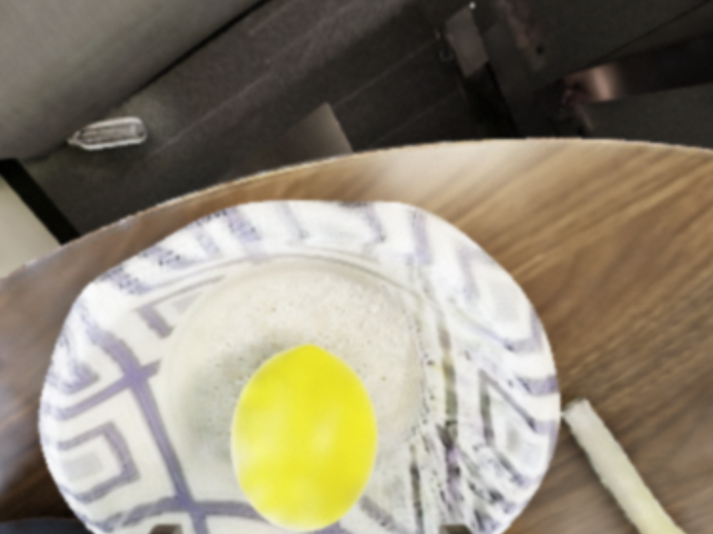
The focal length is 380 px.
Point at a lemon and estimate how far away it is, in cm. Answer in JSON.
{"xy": [315, 399], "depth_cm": 10.1}
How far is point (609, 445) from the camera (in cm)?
15.4
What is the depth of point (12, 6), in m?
0.634
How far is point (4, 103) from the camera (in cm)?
69.3
